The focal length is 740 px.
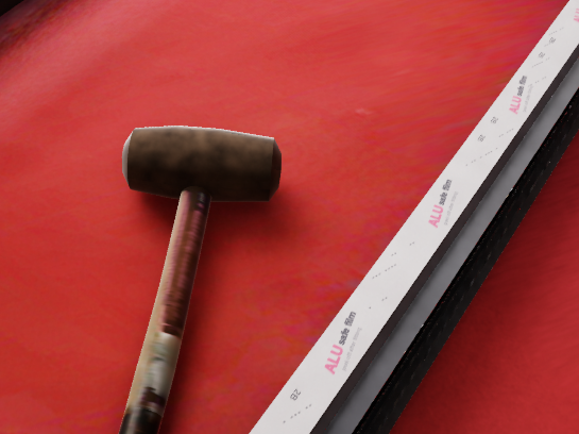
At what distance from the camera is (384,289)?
0.507 m

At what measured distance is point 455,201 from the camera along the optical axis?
555 millimetres

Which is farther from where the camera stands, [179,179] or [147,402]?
[179,179]

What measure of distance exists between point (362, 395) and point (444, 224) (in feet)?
0.475

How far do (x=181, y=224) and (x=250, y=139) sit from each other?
3.46 inches

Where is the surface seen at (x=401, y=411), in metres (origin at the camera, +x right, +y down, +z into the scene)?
(0.077, 0.135, 0.520)

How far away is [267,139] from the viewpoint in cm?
58.6

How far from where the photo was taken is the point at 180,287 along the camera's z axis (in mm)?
532

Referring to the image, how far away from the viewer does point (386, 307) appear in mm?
499

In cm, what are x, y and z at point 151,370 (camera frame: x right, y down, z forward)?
(-9.4, 10.4, 49.6)

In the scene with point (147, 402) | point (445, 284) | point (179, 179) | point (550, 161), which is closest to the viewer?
point (147, 402)

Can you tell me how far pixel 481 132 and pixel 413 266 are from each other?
0.144 metres

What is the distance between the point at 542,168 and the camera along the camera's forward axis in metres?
0.656

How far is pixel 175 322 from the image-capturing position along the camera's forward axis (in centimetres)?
51.9

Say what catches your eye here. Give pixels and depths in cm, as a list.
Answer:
- mallet [205, 164]: 56.9 cm

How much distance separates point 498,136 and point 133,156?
29.0 cm

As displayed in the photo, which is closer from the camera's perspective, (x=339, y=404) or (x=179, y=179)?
(x=339, y=404)

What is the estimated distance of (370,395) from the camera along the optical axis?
470 mm
